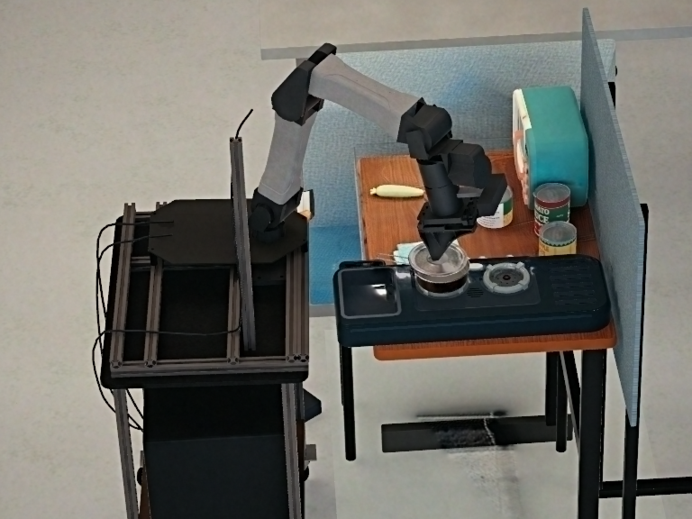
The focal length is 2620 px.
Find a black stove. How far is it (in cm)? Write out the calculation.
Position in the image: (379, 296)
Endpoints: (334, 305), (608, 288)
Span in pixels = √((608 - 334)² + (305 - 288)²) = 275 px
Real span ≈ 47.1 cm
Depth = focal length × real span / span in pixels = 2620 × 47.1 / 275 = 448.7 cm
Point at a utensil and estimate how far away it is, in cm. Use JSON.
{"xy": [395, 193], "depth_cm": 480.6}
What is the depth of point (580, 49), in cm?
499.6
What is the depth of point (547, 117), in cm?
473.8
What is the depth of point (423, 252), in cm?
451.4
